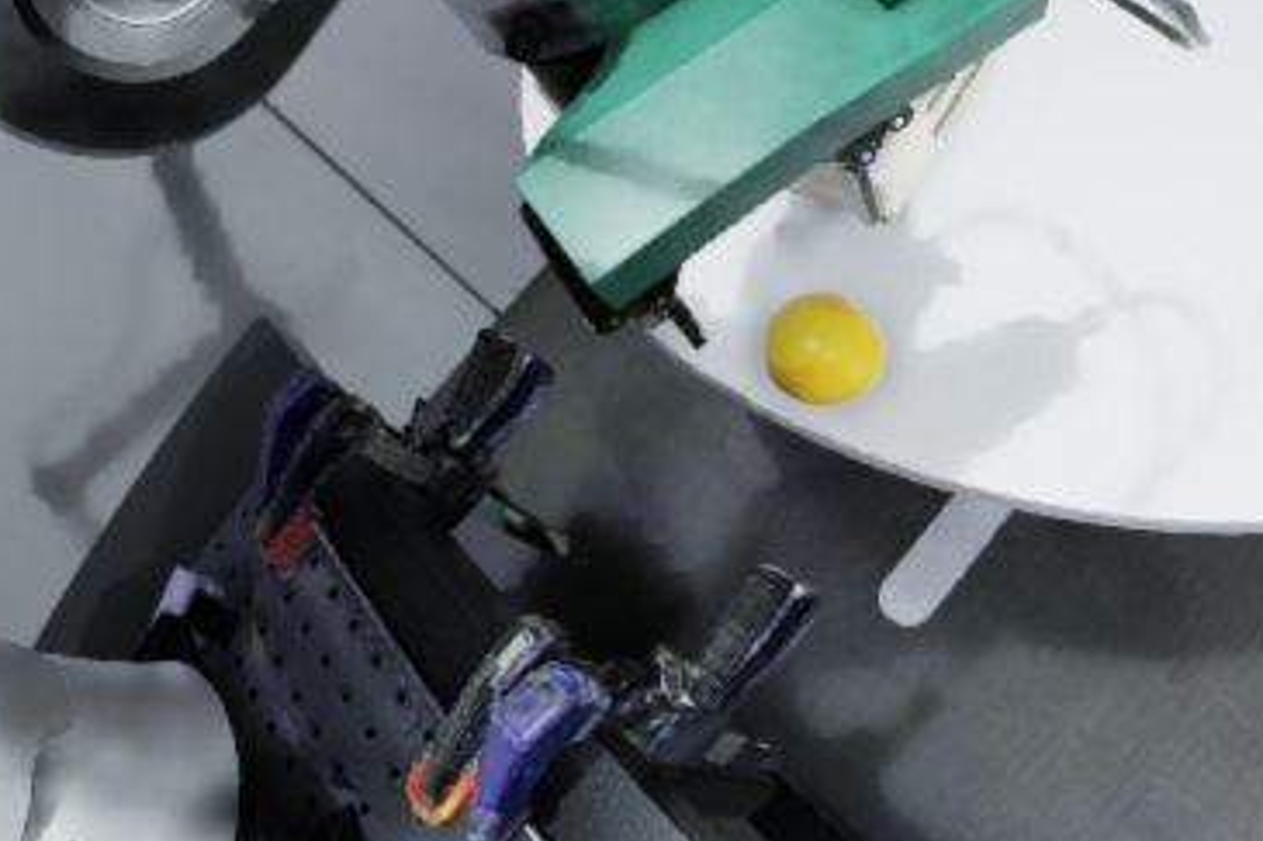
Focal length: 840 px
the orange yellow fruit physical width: 0.061 meters
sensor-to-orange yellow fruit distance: 0.388 meters
